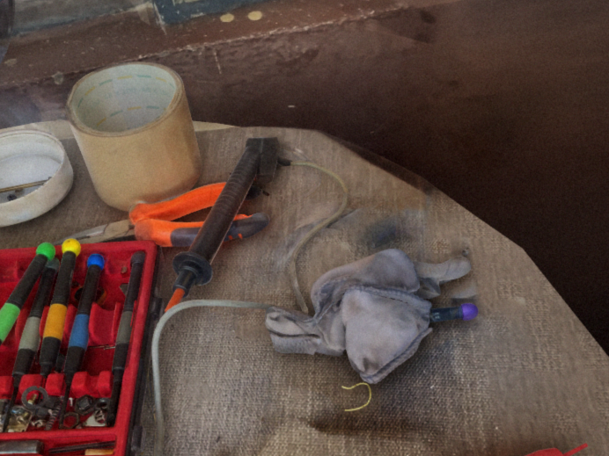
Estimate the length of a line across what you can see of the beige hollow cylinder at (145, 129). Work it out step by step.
Actual size ~ 8.5 cm
Opposite edges: (80, 149), (190, 117)
Size in pixels = sqrt((190 - 80)**2 + (149 - 117)**2) = 115 px
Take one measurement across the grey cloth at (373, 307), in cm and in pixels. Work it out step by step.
Actual size ~ 6.9 cm
Opposite edges: (346, 264), (406, 359)
Size in pixels = sqrt((406 - 346)**2 + (359 - 264)**2) = 112 px
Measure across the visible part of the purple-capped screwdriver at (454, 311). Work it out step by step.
Actual size ~ 3.1 cm
Opposite edges: (429, 313), (478, 311)
Size in pixels = sqrt((478 - 429)**2 + (313 - 311)**2) = 49 px
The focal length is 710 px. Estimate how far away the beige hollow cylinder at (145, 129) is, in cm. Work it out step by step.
Depth = focal length * actual size / size in pixels = 710 * 8.5 / 115 = 52.5 cm
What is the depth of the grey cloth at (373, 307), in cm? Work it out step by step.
Depth = focal length * actual size / size in pixels = 710 * 6.9 / 112 = 43.7 cm
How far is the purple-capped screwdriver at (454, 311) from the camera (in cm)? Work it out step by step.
Depth = focal length * actual size / size in pixels = 710 * 3.1 / 49 = 44.9 cm
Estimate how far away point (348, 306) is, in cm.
43.0
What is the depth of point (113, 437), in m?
0.411
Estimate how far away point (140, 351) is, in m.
0.445
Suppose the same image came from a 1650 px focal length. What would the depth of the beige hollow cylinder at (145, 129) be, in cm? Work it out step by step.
Depth = focal length * actual size / size in pixels = 1650 * 8.5 / 115 = 122.0 cm
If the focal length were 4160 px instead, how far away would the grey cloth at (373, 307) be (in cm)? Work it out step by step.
Depth = focal length * actual size / size in pixels = 4160 * 6.9 / 112 = 256.3 cm
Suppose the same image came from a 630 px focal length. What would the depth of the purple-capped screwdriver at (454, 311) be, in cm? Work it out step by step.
Depth = focal length * actual size / size in pixels = 630 * 3.1 / 49 = 39.9 cm
